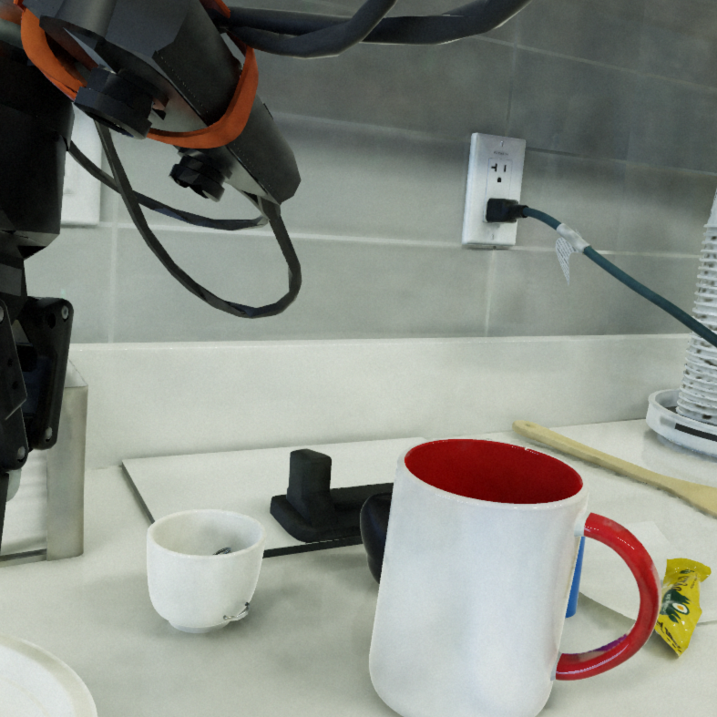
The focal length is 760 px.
Query: How far off is the white tea cup located at (175,592) from whoever took this picture?
A. 0.390 meters B. 0.869 meters C. 0.583 meters
Result: A
Query: How far off is the yellow packet located at (672,618) from whoever took this picture?
A. 0.244 meters B. 0.789 meters C. 0.439 meters
Result: C
Query: How far off is the black block located at (309,481) from whoever took this picture?
A. 0.785 meters B. 0.355 meters C. 0.528 meters
Result: C
Query: How far off is the dark teal power cable located at (576,240) from whoever took this picture?
A. 0.700 meters B. 1.430 meters C. 0.343 meters
Result: A
